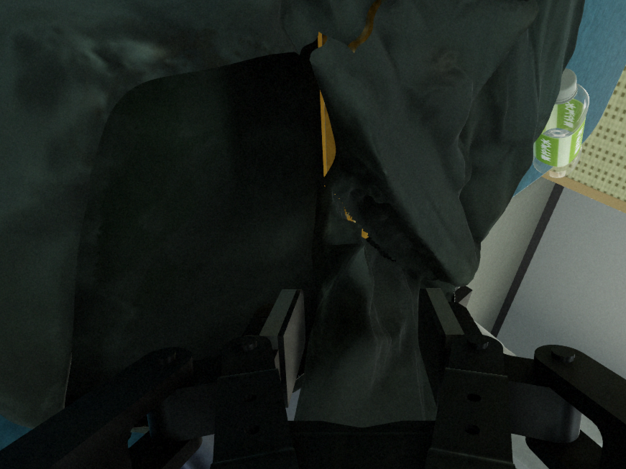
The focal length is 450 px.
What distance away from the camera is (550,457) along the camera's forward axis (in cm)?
9.7

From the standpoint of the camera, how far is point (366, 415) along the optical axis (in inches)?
7.20

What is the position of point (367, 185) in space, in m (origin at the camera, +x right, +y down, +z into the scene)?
(0.025, -0.021, 0.198)

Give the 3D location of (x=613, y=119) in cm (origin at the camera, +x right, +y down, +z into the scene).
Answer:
(76.9, -29.4, 110.2)

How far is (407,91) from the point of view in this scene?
204 millimetres

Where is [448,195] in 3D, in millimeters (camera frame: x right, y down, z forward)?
(78, -22, 254)

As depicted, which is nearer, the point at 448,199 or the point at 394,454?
the point at 394,454

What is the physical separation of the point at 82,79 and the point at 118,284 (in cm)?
11.6

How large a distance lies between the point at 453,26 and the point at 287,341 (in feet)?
0.584

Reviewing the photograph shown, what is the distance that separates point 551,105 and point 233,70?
0.912ft

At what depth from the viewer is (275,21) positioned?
15.8 centimetres

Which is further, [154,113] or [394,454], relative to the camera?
[154,113]

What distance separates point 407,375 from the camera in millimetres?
232

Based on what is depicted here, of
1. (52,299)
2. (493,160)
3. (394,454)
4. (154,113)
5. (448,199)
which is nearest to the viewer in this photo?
(394,454)

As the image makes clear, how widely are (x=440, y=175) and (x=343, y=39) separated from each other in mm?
96

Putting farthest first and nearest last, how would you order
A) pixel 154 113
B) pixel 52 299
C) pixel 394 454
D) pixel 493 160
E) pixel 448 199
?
1. pixel 493 160
2. pixel 448 199
3. pixel 154 113
4. pixel 52 299
5. pixel 394 454

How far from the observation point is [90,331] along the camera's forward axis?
225 millimetres

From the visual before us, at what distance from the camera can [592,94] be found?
0.662 meters

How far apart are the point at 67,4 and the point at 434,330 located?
132 millimetres

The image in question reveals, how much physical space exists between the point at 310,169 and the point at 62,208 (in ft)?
0.511

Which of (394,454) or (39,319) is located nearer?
(394,454)

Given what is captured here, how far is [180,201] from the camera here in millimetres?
223

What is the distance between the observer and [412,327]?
0.273 m
